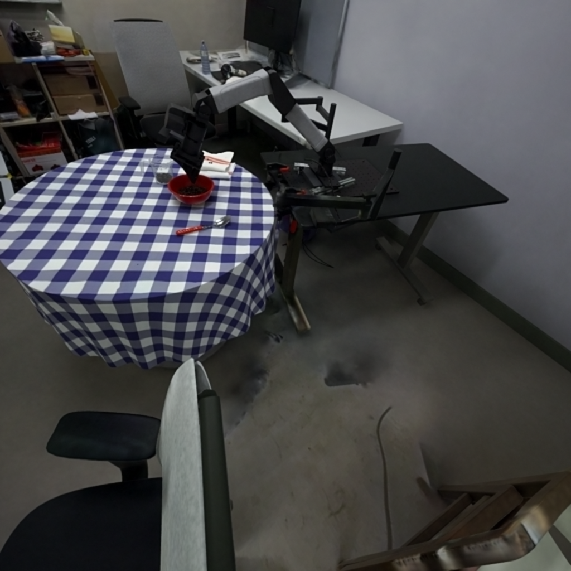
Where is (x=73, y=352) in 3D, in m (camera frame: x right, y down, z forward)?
(-0.727, 0.231, 1.018)

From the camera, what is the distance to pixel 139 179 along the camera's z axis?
1.18 metres

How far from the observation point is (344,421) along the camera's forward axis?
4.428 ft

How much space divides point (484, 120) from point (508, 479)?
63.67 inches

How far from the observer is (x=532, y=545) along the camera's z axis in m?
0.46

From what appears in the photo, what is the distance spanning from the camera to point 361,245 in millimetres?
2201

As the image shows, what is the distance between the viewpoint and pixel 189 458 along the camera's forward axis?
259mm

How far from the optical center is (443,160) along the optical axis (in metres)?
1.55

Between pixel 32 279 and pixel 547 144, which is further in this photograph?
pixel 547 144

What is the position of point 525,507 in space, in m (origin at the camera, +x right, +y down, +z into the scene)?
(0.429, 0.396, 0.529)

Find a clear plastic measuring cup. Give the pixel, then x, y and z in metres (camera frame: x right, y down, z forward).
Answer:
(160, 175), at (-0.478, -0.420, 1.135)

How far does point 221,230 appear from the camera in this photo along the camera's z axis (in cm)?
101.2

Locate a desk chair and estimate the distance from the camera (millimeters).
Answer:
[150, 63], 2153 millimeters

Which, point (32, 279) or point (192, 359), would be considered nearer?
point (192, 359)

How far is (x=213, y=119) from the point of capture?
236.4 cm

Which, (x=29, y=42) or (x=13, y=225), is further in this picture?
(x=29, y=42)

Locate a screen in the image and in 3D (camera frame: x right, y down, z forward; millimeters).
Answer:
(274, 21), at (-81, -1956, 2195)

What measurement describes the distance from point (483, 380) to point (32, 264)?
1.97m

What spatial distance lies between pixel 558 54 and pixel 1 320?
284.8cm

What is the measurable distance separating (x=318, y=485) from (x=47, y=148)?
2.79 m

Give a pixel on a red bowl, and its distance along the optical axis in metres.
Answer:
(178, 182), 1.119 metres
